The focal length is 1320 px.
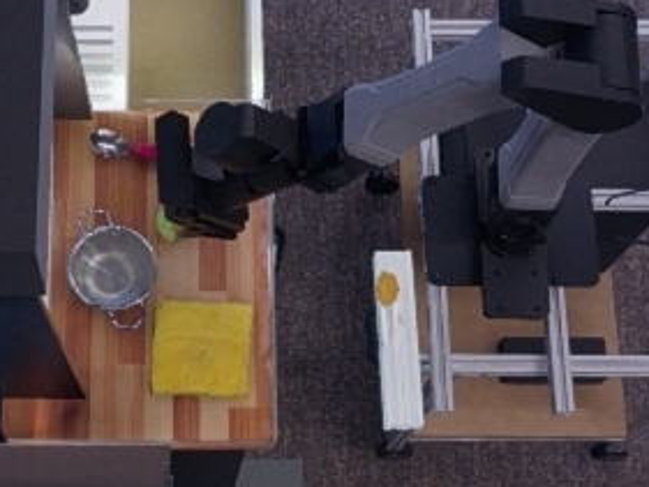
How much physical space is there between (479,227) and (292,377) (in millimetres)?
548

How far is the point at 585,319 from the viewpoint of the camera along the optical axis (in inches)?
73.58

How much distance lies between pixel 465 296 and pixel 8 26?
96.9 cm

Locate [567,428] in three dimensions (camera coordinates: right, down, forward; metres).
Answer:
(0.319, 0.247, 1.811)

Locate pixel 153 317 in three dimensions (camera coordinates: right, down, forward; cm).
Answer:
(-18.6, 8.0, 143.1)

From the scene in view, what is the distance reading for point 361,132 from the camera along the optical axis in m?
1.215

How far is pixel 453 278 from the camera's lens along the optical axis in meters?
1.491

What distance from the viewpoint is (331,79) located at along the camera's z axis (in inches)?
84.59

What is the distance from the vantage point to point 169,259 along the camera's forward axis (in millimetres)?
1456

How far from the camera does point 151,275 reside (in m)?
1.426

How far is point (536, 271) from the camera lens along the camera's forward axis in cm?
148.3

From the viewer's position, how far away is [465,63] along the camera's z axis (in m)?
1.142

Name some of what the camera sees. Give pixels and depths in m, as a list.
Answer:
- silver metal wok (123, 257): 1.449 m
- yellow cloth (209, 365): 1.410 m

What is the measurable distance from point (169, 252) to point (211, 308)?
0.270 ft

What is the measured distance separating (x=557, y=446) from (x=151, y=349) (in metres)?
0.787
